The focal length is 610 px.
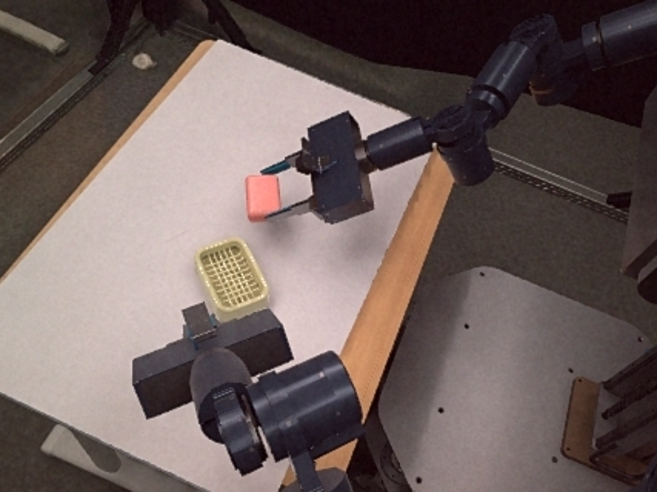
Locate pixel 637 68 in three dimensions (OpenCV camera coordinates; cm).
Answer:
(109.5, -62.9, 213.7)

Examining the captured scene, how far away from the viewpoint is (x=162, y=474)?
1.38 m

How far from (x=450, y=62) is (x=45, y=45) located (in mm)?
1421

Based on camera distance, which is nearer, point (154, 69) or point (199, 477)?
point (199, 477)

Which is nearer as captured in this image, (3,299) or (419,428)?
(3,299)

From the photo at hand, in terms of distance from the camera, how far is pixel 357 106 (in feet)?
4.04

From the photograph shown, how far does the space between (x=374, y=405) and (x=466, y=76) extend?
4.934 feet

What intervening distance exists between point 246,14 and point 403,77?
654 mm

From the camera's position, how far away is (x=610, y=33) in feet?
3.08

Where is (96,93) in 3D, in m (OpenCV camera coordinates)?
(-0.764, -0.504, 2.029)

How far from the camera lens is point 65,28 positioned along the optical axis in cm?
217.6

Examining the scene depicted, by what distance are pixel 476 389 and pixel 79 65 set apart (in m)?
1.70

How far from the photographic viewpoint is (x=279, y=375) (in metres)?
0.50

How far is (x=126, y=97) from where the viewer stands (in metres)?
2.04

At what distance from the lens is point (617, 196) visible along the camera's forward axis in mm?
1991

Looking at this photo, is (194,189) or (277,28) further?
(277,28)

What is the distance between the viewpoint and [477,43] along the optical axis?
7.267ft
